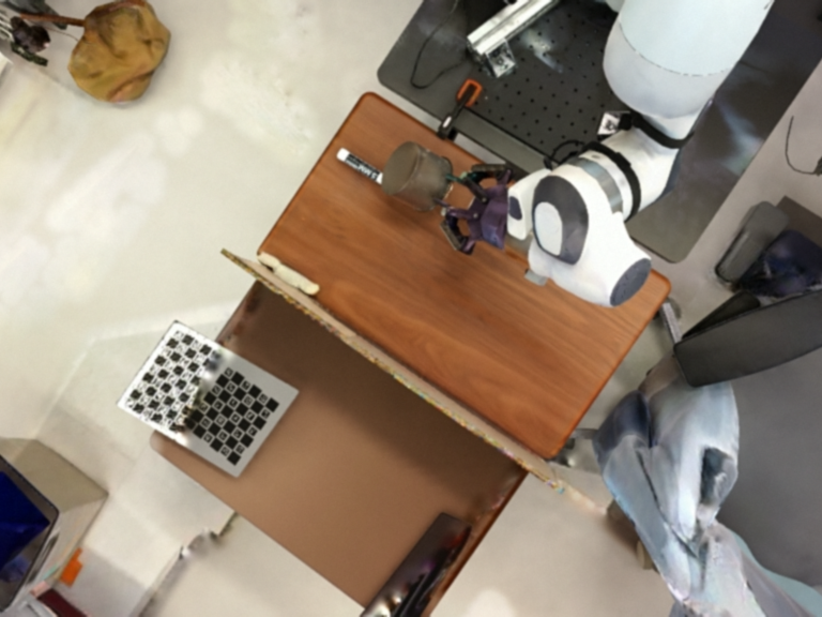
Question: Before I pick it up, is the chequered board at pixel (194, 382) wider than 0.51 m?
A. No
B. Yes
Answer: A.

Question: Which sits closer to the camera, the silver metal pot or the yellow-brown pouch at pixel (116, 72), in this frame?
A. the silver metal pot
B. the yellow-brown pouch
Answer: A.

Question: How far is the dark rectangular slab at pixel (411, 596) from where the picture was taken?
A. 0.71 m
B. 1.33 m
Answer: B.

Question: If I'm looking through this camera, how far away is the trash bin at pixel (0, 528)?
A. 1.88 m
B. 3.54 m
Answer: A.

